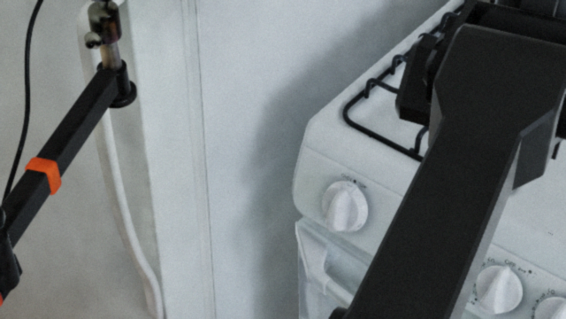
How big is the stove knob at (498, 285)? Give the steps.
Real size ≈ 5.2 cm
Edge pixels: (495, 266), (503, 312)
Apparent size = √((503 - 495)² + (312 - 266)²) = 47 px
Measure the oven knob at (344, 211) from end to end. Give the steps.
Real size ≈ 6.0 cm
Edge pixels: (344, 180), (344, 231)
Apparent size = 231 - 180 = 51 px
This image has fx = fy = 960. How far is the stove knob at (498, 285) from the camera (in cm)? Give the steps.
Depth = focal length × real size / apparent size = 960 × 5.2 / 47 = 106.2 cm
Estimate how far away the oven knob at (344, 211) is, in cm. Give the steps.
Depth = focal length × real size / apparent size = 960 × 6.0 / 51 = 112.9 cm
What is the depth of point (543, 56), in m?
0.47
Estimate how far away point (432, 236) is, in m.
0.41
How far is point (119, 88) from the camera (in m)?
0.86
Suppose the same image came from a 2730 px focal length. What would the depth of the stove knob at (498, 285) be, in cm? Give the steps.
Depth = focal length × real size / apparent size = 2730 × 5.2 / 47 = 302.0 cm
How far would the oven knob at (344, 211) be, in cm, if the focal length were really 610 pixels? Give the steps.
Depth = focal length × real size / apparent size = 610 × 6.0 / 51 = 71.8 cm
